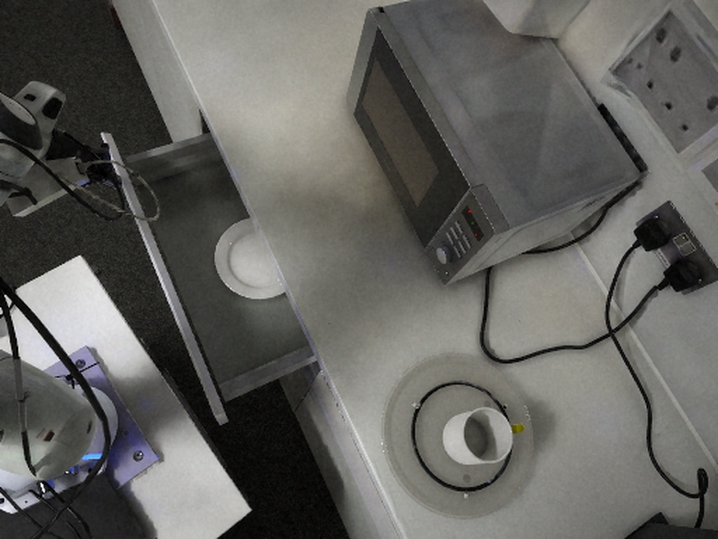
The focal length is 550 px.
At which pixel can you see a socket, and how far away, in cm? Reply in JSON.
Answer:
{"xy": [700, 254], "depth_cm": 86.5}

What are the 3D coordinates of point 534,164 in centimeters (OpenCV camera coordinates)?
(27.3, -16.2, 84.9)

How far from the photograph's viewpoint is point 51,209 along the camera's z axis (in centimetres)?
186.4

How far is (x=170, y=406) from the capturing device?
39.57 inches

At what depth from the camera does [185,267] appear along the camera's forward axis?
1.16 metres

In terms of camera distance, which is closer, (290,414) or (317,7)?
(317,7)

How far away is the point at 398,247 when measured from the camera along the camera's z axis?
104.1 cm

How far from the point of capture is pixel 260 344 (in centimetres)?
112.6

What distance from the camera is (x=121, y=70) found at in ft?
6.91

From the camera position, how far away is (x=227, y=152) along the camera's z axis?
1.05 meters

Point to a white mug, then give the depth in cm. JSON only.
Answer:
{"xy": [483, 440], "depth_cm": 92.3}

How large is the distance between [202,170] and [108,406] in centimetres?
55.4

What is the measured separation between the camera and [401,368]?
0.96m

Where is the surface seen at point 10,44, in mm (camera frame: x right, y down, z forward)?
(-1312, -847, 2060)

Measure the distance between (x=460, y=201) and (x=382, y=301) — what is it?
0.25 m

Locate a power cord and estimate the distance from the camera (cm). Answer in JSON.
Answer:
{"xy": [700, 476], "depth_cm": 89.6}

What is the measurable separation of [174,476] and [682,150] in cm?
98.9

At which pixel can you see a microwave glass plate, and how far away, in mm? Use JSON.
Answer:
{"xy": [397, 447], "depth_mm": 901}

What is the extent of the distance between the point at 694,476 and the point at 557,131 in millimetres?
667

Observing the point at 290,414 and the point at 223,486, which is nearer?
the point at 223,486

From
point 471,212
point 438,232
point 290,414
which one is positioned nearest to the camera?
point 471,212
